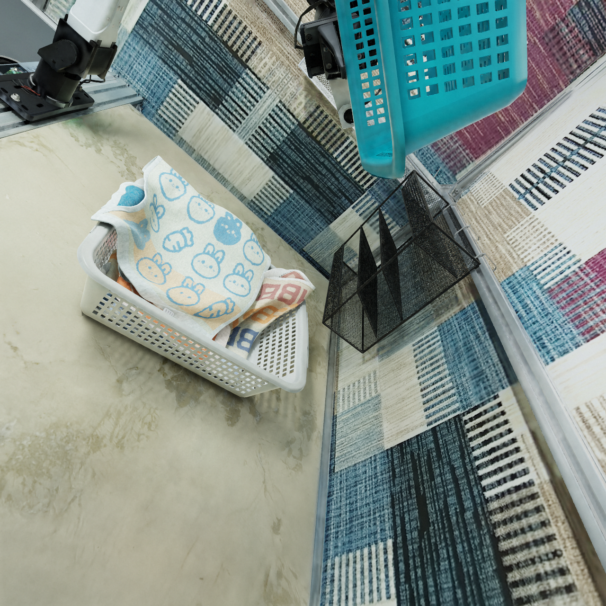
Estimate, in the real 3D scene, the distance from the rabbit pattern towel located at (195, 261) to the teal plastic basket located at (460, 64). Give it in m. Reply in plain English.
The distance is about 0.475 m.

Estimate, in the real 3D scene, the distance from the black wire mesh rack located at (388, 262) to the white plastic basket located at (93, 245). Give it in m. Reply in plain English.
The distance is about 0.478 m.

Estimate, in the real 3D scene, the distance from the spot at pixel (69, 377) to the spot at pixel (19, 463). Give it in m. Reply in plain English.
The distance is about 0.106 m.

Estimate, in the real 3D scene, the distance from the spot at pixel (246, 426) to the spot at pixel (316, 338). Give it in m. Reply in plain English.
The distance is about 0.340 m.

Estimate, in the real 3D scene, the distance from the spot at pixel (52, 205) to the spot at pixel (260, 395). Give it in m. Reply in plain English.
The distance is about 0.437 m.

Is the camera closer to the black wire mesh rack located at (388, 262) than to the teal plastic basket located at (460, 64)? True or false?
False.

